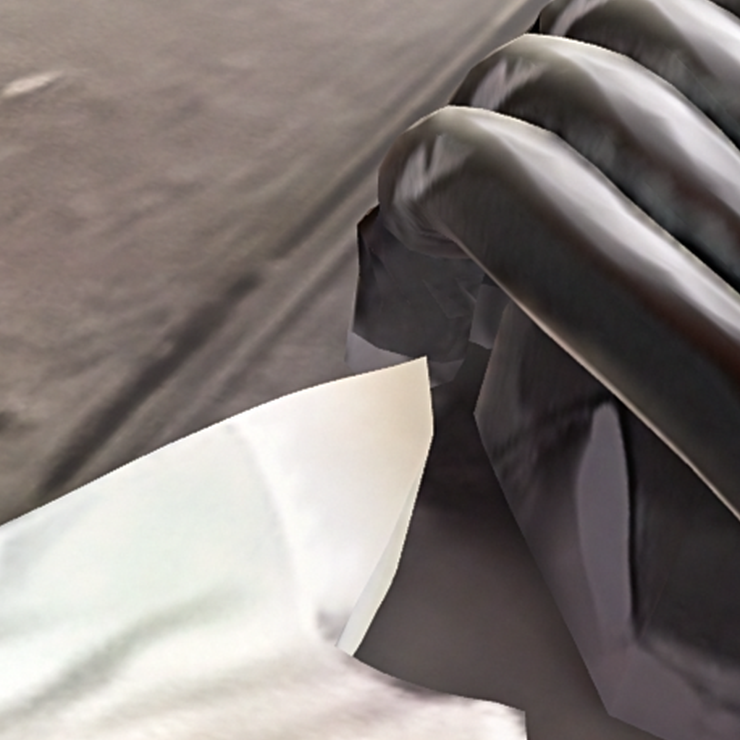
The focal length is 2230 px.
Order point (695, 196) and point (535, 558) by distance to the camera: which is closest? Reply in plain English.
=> Comparing point (695, 196) and point (535, 558), the smaller distance from the camera belongs to point (695, 196).
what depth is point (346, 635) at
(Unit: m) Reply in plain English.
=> Looking through the camera, point (346, 635) is about 0.326 meters away.
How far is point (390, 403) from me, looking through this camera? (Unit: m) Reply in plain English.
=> Measured from the camera, point (390, 403) is 0.335 meters away.
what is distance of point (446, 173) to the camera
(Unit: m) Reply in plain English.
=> Point (446, 173) sits 0.323 meters from the camera.
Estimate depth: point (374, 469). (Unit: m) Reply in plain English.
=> The depth of point (374, 469) is 0.329 meters.
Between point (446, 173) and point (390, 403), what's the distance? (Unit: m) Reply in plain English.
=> The real-world distance between point (446, 173) and point (390, 403) is approximately 0.037 meters.
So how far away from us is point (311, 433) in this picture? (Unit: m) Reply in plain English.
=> Along the camera's viewing axis, point (311, 433) is 0.327 meters out.
